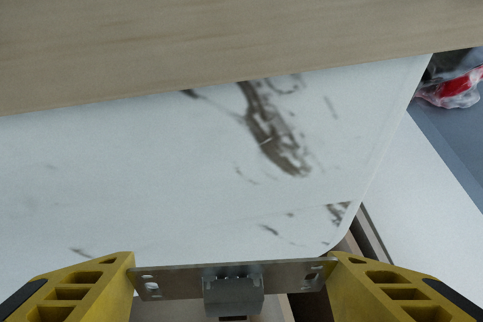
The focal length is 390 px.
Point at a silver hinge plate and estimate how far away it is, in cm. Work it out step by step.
Pixel: (186, 285)
Edge pixels: (139, 296), (322, 286)
Size in the image = sqrt((322 - 139)**2 + (296 - 286)**2) = 183 px
Actual size ~ 7.4 cm
Distance = focal length * actual size / size in the image = 390 * 7.4 / 183 = 15.8 cm
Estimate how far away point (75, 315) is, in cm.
10.0
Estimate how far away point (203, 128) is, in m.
0.210
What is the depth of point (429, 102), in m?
1.132
